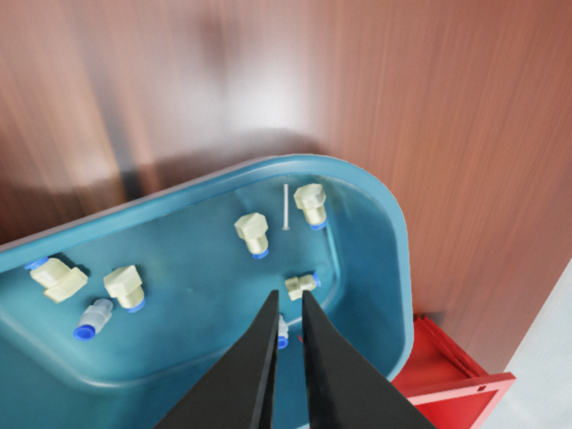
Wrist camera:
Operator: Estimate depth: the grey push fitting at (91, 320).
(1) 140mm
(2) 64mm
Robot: (1) 140mm
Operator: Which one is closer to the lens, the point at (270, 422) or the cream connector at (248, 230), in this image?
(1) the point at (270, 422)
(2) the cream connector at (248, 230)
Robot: (1) the point at (270, 422)
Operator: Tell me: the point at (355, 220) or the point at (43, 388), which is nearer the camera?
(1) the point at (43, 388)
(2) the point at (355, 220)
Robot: (2) the point at (355, 220)
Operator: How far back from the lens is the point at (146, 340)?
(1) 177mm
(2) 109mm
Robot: (1) 177mm
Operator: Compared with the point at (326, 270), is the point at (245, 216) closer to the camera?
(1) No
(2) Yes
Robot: (2) Yes
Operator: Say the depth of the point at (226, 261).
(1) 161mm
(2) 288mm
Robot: (1) 161mm
